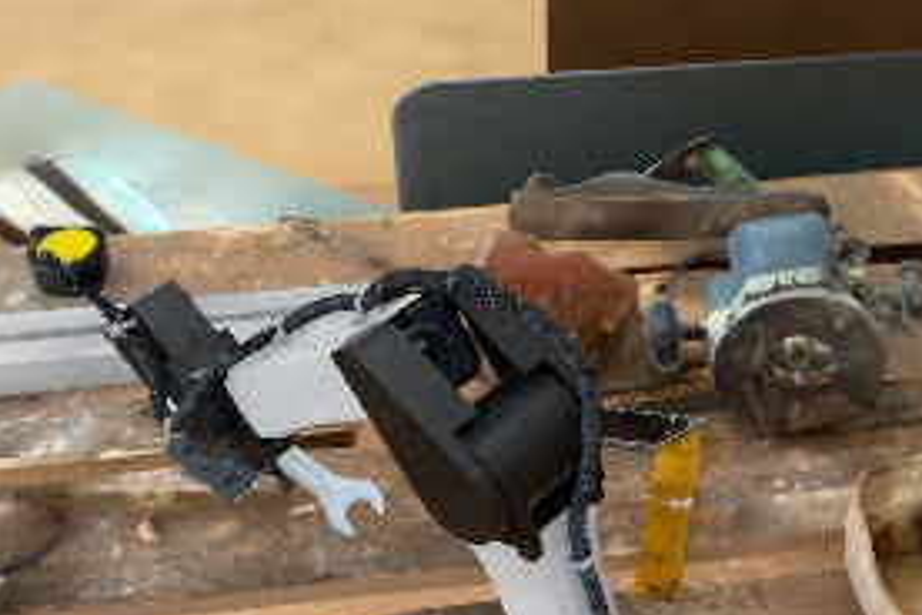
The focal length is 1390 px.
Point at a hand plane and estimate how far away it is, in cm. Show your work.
Pixel: (643, 218)
Opposite edges: (669, 154), (669, 240)
Size in the image = 240 - 154 = 86 px
Real size ≈ 9.6 cm
Distance from the camera = focal length * real size / size in the image = 1390 * 9.6 / 86 = 155.2 cm
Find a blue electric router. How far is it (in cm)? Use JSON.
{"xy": [786, 299], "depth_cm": 118.3}
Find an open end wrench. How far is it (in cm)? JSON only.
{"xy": [342, 496], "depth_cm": 114.5}
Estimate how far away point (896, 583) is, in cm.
114.5
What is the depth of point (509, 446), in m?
0.703
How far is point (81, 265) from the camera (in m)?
1.342
